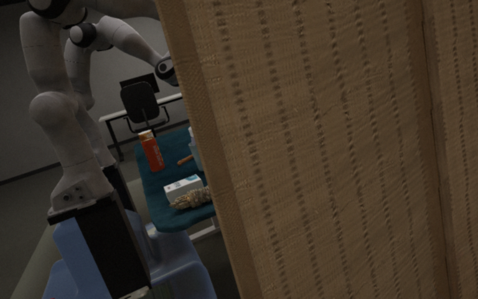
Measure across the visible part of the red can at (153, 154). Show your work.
Physical size ~ 14.0 cm
Edges: (147, 138), (159, 170)
Size in the image = sqrt((159 - 147)**2 + (170 - 138)**2) = 34 px
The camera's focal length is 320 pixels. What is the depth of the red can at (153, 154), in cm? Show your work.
Depth = focal length * physical size / size in the image = 320 * 14.0 / 34 = 131.8 cm
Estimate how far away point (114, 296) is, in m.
1.186
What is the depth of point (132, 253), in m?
1.181
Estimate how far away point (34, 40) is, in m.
0.978
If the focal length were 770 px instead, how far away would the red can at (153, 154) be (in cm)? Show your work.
Depth = focal length * physical size / size in the image = 770 * 14.0 / 34 = 317.1 cm
